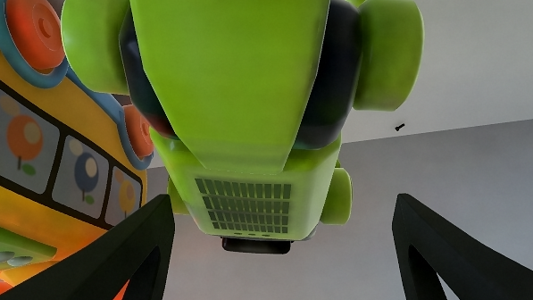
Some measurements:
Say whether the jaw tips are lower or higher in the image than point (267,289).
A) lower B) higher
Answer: B
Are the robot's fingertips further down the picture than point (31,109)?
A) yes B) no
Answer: A
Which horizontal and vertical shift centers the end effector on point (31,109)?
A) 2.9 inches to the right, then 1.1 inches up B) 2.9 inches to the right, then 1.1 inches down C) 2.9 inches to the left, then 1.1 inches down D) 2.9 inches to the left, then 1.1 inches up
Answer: D
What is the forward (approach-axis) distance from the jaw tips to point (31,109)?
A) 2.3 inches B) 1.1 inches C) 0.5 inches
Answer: C
